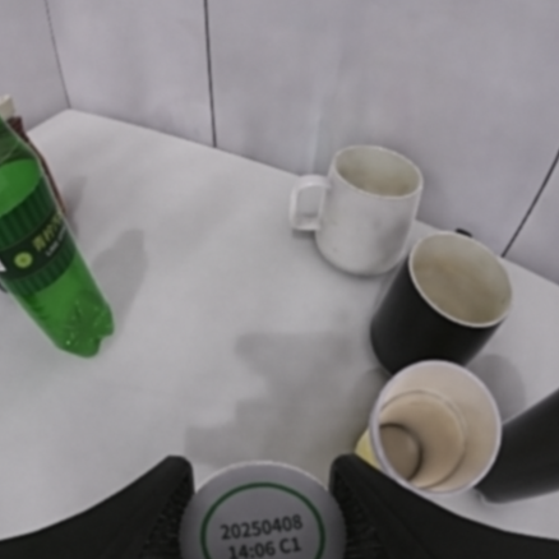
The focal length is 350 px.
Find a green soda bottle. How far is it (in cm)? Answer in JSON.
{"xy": [42, 283], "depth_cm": 18.2}
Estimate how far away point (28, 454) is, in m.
0.192
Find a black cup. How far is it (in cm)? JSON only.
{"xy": [423, 320], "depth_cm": 19.5}
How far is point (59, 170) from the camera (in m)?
0.455
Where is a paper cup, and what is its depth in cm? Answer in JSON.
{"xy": [458, 426], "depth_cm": 16.4}
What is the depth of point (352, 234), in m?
0.286
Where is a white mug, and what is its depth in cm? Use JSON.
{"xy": [377, 227], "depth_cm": 27.4}
